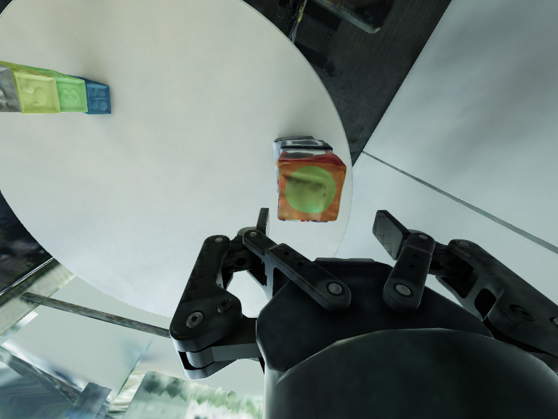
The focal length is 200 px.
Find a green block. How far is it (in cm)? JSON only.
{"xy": [73, 100], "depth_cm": 34.9}
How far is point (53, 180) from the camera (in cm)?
49.9
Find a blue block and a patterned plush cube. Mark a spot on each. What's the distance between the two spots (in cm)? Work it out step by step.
Blue block: pixel (96, 102), depth ≈ 39.1 cm
Patterned plush cube: pixel (296, 145), depth ≈ 30.0 cm
Gap in the image plane ≈ 40.2 cm
Depth gap = 39.1 - 30.0 = 9.1 cm
Total distance = sqrt(gap in the image plane^2 + depth gap^2) = sqrt(40.2^2 + 9.1^2) = 41.2 cm
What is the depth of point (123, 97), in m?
0.413
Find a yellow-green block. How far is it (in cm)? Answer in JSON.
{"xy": [34, 84], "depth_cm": 28.7}
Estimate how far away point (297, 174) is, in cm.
23.0
